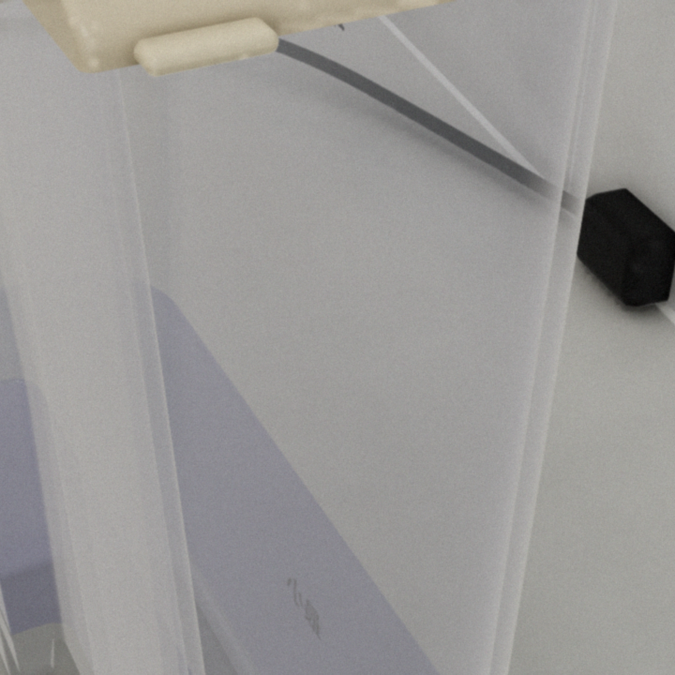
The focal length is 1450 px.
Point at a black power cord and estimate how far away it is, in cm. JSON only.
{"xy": [647, 249], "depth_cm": 48.6}
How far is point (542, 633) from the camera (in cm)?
38.3
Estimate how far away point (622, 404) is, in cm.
46.1
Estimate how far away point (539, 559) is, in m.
0.405
